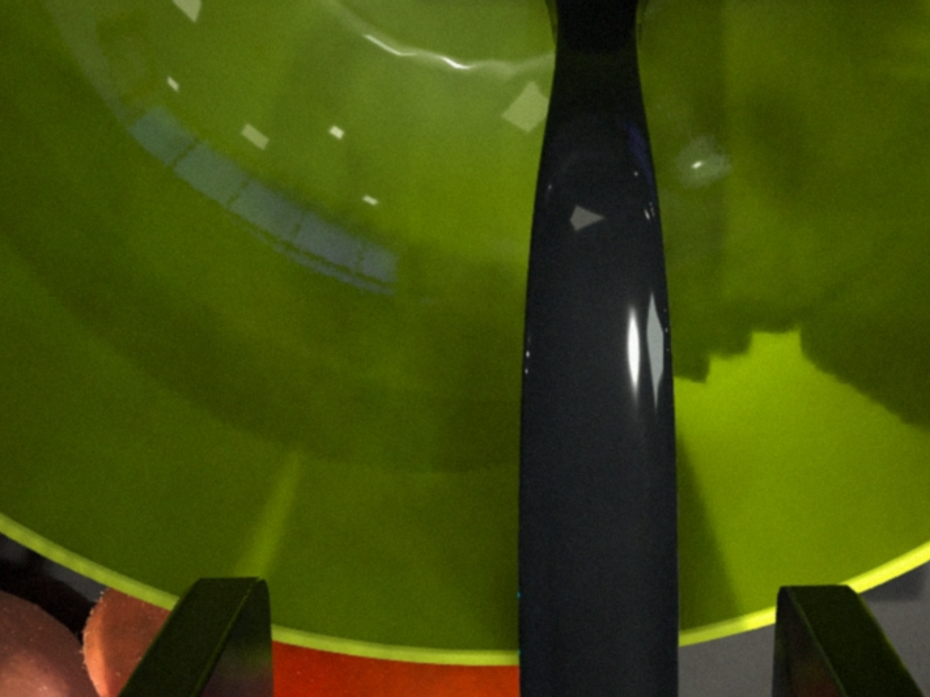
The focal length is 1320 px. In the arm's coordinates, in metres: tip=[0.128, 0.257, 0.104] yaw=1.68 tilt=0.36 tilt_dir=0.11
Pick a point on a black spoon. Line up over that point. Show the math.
Black spoon: pixel (610, 672)
Spot straight below the gripper: (521, 135)
Gap right in the image ≈ 0.011 m
Gap up in the image ≈ -0.039 m
Image right, in the arm's axes = (cos(yaw), sin(yaw)) = (cos(1.68), sin(1.68)) = (-0.109, 0.994)
Image up, in the arm's axes = (-sin(yaw), cos(yaw)) = (-0.994, -0.109)
Move = gap right × image right + gap up × image up = 0.011 × (-0.109, 0.994) + (-0.039) × (-0.994, -0.109) = (0.038, 0.015) m
Goal = tip + move = (0.128, 0.257) + (0.038, 0.015) = (0.166, 0.272) m
Distance to move = √(0.038² + 0.015²) = 0.041 m
Lined up to begin with (within 0.02 m)? 0.041 ≥ 0.02, so no
